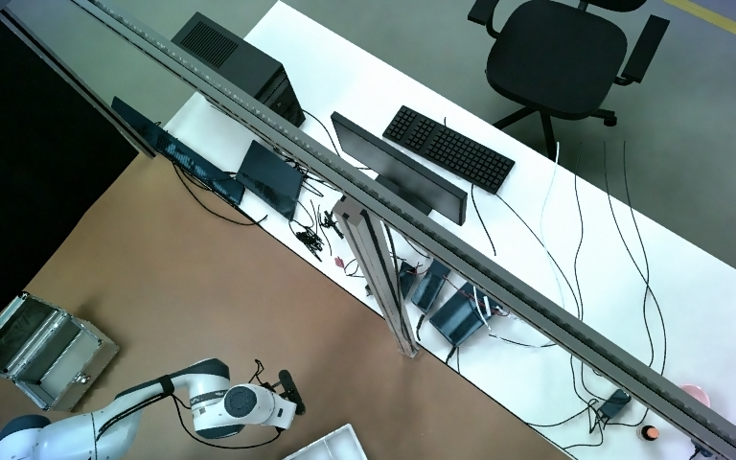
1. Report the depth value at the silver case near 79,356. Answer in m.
1.97 m
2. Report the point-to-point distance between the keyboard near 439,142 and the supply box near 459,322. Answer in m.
0.61 m
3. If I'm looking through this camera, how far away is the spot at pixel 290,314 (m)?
1.94 m
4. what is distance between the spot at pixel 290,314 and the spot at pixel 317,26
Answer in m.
1.09 m
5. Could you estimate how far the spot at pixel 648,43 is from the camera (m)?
2.13 m
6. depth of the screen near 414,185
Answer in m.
1.83 m
